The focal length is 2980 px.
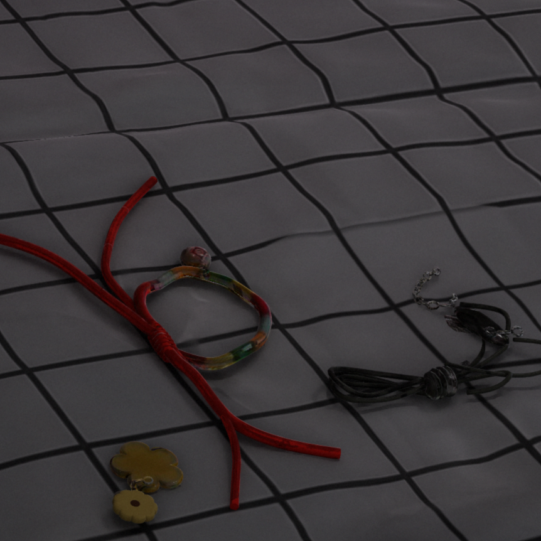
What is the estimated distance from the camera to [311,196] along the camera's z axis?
1.028 meters

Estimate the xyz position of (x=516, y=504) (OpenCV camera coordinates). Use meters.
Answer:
(0.076, 0.072, 0.915)

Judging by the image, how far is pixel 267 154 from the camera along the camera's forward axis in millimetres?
1045

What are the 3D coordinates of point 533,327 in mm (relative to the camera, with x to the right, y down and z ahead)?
(89, 19, 1002)

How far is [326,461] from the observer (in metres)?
0.913

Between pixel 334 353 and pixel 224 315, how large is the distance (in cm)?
3.8

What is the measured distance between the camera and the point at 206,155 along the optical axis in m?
1.034

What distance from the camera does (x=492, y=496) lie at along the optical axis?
0.918 meters

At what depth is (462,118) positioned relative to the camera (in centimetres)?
109.6

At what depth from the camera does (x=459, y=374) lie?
959mm

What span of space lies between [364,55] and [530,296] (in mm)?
146

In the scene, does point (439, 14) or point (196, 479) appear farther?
point (439, 14)

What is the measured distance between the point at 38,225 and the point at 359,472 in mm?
148

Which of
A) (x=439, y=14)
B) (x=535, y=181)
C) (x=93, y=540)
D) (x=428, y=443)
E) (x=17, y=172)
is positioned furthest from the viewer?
(x=439, y=14)

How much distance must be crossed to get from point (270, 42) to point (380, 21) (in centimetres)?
5.2

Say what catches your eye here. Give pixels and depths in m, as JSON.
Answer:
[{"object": "red string bracelet", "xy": [268, 438], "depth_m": 0.911}, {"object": "dark cord necklace", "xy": [433, 383], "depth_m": 0.949}, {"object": "multicolour string bracelet", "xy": [199, 258], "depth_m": 0.981}]

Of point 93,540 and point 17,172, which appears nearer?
point 93,540

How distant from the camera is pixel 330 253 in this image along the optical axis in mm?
1006
